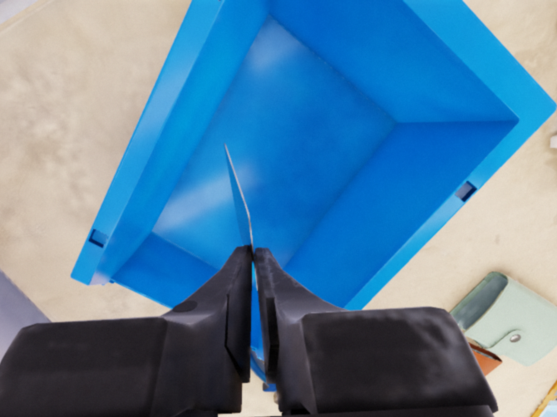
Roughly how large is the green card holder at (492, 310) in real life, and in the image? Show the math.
Real size: about 10.9 cm
Opposite edges: (468, 294), (554, 348)
Apparent size = sqrt((554 - 468)^2 + (348 - 294)^2) = 102 px
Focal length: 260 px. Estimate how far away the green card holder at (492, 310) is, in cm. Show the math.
Distance from the camera = focal length * real size / apparent size = 260 * 10.9 / 102 = 27.8 cm
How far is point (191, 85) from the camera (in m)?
0.116
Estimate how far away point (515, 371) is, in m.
0.341
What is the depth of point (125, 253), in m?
0.192
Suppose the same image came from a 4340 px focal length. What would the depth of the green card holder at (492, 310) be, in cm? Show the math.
Distance from the camera = focal length * real size / apparent size = 4340 * 10.9 / 102 = 463.8 cm
